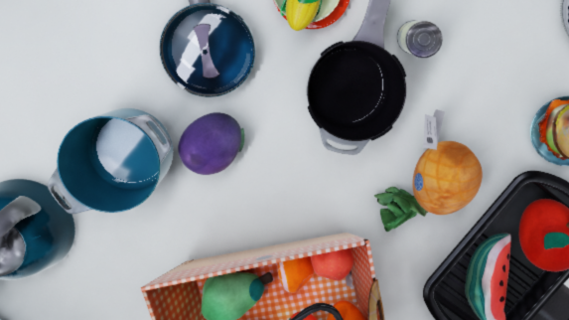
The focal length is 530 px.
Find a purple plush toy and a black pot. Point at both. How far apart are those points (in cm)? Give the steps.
Purple plush toy: pixel (197, 151), depth ≈ 62.3 cm
Black pot: pixel (347, 111), depth ≈ 68.2 cm
Difference in the image plane ≈ 18.2 cm
Depth difference = 68.2 - 62.3 = 5.9 cm
Distance = √(difference in the image plane² + depth difference²) = √(18.2² + 5.9²) = 19.1 cm
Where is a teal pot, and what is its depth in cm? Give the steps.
Location: (96, 174)
Edges: (108, 111), (111, 212)
Span in pixels = √((111 - 108)² + (212 - 111)²) = 101 px
True span ≈ 11.8 cm
Distance from the camera = focal length · true span / span in pixels = 530 · 11.8 / 101 = 61.9 cm
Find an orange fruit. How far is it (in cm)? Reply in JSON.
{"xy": [441, 173], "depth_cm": 62.8}
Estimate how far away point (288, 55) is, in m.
0.675
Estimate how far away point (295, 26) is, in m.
0.607
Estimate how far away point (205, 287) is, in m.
0.675
